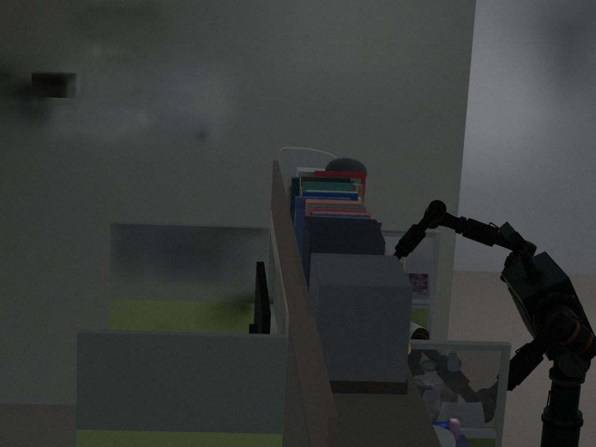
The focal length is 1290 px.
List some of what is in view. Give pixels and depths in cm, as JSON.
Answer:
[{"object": "book", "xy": [307, 202], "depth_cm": 396.3}]

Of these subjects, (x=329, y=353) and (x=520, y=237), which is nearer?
(x=329, y=353)

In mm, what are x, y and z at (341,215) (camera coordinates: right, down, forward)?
(128, -25, 3804)

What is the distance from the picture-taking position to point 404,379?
3146mm

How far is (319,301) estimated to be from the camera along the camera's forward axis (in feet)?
10.116

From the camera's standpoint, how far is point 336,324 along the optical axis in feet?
10.167

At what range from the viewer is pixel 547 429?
14.715 ft

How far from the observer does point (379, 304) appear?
309.3 centimetres

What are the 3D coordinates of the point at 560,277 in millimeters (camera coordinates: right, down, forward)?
(867, 179, 4242)

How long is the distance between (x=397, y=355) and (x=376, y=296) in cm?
16.0

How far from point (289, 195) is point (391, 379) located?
1578 millimetres

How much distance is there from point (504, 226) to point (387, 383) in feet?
4.455

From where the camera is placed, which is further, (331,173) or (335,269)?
(331,173)

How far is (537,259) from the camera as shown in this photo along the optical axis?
448.1 centimetres

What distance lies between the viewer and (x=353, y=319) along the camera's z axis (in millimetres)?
3099

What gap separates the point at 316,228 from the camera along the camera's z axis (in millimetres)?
3448

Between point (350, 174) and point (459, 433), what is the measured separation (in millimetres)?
1043

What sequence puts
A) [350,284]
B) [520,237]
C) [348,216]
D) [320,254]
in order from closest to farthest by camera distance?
[350,284] < [320,254] < [348,216] < [520,237]
